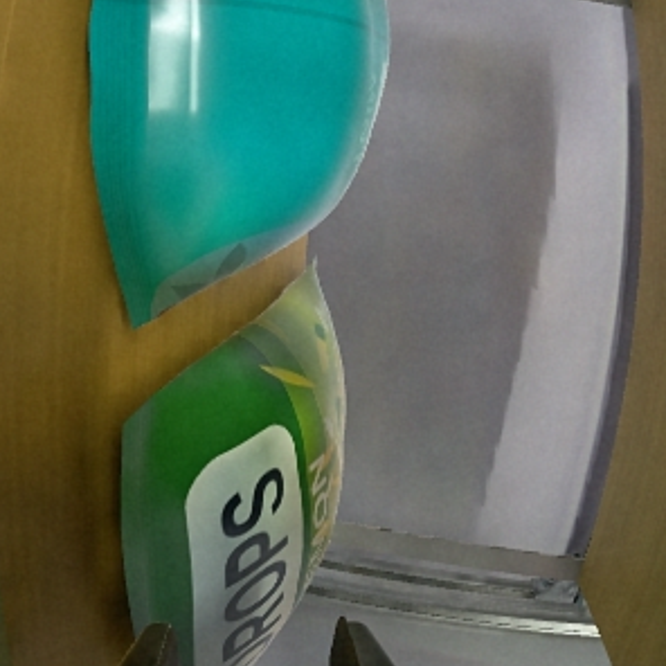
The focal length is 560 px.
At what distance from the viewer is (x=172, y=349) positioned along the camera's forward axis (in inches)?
4.97

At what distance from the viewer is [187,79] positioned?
90mm

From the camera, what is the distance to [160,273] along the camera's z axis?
10.3 centimetres

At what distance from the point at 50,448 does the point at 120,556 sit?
40 mm

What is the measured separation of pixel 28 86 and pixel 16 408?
0.160 feet

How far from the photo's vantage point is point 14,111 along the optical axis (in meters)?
0.07

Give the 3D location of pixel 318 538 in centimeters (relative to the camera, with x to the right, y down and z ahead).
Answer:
(-0.3, 6.1, 15.8)

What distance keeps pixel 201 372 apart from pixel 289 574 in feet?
0.23

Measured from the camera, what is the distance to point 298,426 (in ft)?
0.47

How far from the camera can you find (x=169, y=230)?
0.331 ft

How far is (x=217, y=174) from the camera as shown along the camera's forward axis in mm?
100

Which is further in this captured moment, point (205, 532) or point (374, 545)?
point (374, 545)

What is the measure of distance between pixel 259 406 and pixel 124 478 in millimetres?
43

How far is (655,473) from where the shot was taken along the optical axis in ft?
0.62

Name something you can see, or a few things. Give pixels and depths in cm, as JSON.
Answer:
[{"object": "green snack bag", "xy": [257, 475], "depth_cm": 12.5}]

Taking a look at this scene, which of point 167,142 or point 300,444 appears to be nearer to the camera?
point 167,142

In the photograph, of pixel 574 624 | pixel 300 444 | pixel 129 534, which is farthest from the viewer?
pixel 574 624

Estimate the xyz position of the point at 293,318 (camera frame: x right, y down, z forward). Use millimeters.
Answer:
(-12, -4, 167)
